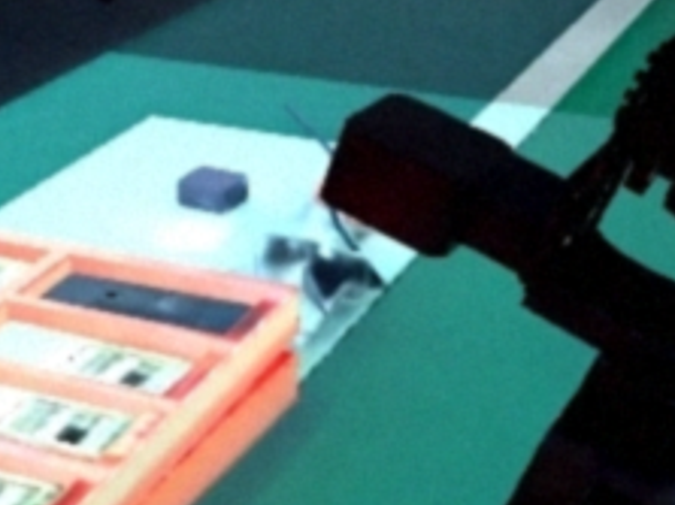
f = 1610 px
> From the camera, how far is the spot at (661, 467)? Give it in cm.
49.4
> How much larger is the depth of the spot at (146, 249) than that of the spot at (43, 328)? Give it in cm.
25.8
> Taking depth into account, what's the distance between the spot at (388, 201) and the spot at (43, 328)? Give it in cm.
42.5
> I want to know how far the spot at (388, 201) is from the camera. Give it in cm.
50.6
